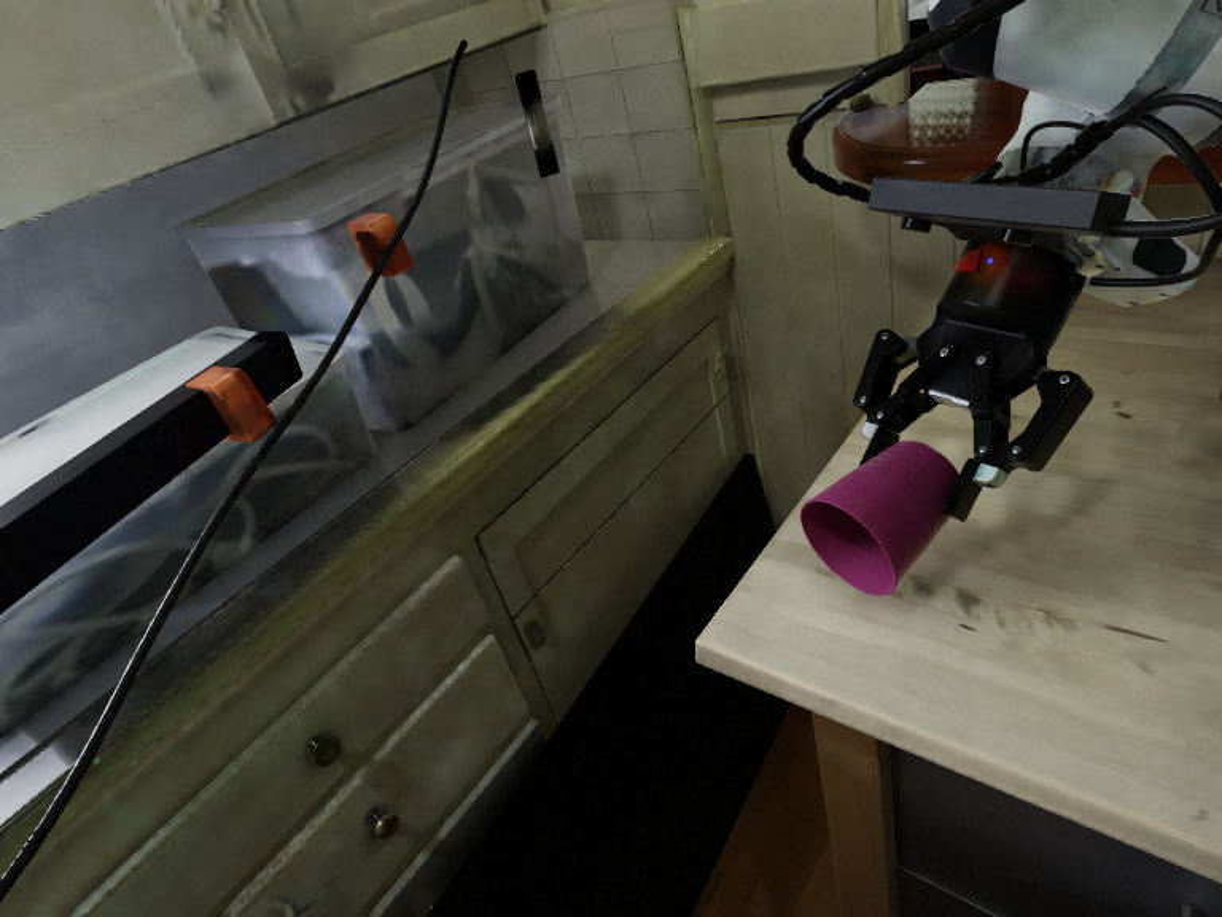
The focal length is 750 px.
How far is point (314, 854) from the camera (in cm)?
76.2
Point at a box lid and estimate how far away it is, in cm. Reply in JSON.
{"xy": [400, 155], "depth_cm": 92.4}
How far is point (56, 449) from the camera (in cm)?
76.0
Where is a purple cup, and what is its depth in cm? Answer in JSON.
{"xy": [885, 518], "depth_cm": 44.8}
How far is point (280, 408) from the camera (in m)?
0.742
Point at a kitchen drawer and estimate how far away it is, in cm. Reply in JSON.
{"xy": [280, 763], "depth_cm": 70.7}
